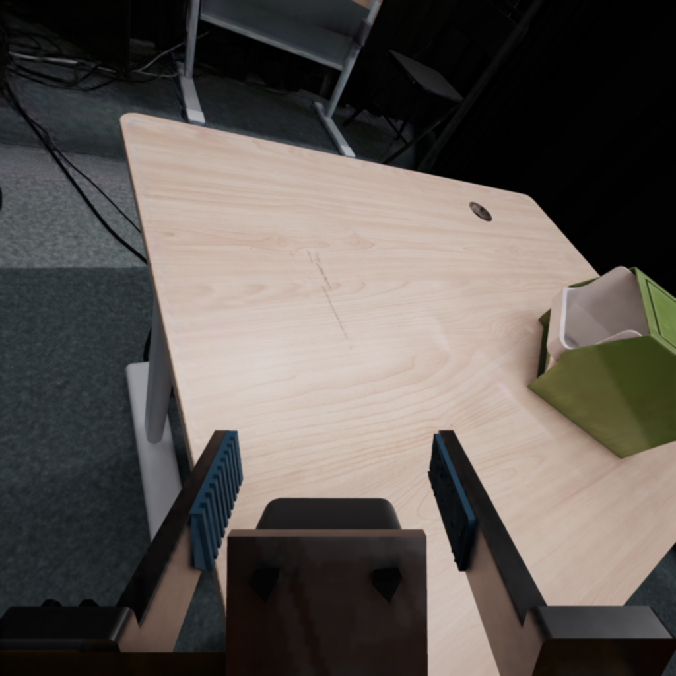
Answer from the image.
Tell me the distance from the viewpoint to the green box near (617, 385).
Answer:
About 37.1 cm.
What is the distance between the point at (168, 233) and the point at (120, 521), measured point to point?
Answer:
About 62.9 cm.
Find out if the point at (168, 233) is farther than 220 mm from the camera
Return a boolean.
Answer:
True
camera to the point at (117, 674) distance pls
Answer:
About 6.7 cm.
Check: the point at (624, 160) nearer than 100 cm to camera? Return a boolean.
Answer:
False
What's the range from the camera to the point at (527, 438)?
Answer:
About 37.5 cm.
